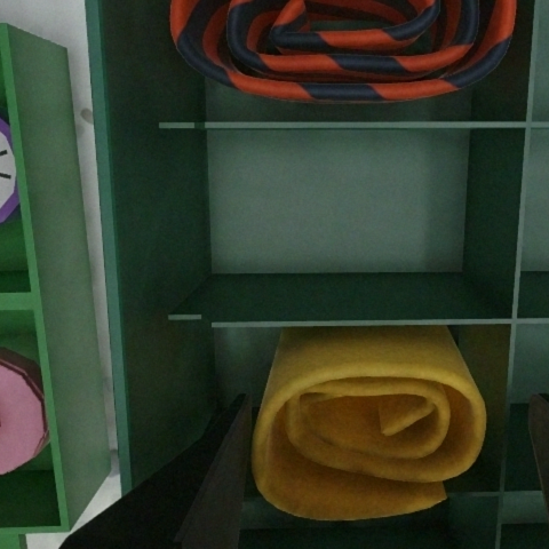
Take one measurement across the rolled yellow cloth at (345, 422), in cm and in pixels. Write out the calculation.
Actual span ~ 6.8 cm
Opposite edges: (256, 422), (485, 422)
Apparent span = 485 - 256 = 229 px
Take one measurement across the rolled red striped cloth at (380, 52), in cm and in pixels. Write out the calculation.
Actual span ~ 9.0 cm
Opposite edges: (179, 52), (506, 52)
Apparent span = 506 - 179 = 327 px
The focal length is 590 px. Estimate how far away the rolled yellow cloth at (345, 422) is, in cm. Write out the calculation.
Distance from the camera = focal length * actual span / apparent span = 590 * 6.8 / 229 = 17.5 cm
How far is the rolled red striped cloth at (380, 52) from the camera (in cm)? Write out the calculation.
Distance from the camera = focal length * actual span / apparent span = 590 * 9.0 / 327 = 16.2 cm
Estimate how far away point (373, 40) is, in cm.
17.1
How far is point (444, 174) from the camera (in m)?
0.237
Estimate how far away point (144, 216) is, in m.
0.176
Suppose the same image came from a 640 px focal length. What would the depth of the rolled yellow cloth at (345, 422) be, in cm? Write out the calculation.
Distance from the camera = focal length * actual span / apparent span = 640 * 6.8 / 229 = 19.0 cm
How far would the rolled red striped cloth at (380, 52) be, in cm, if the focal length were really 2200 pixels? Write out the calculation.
Distance from the camera = focal length * actual span / apparent span = 2200 * 9.0 / 327 = 60.6 cm
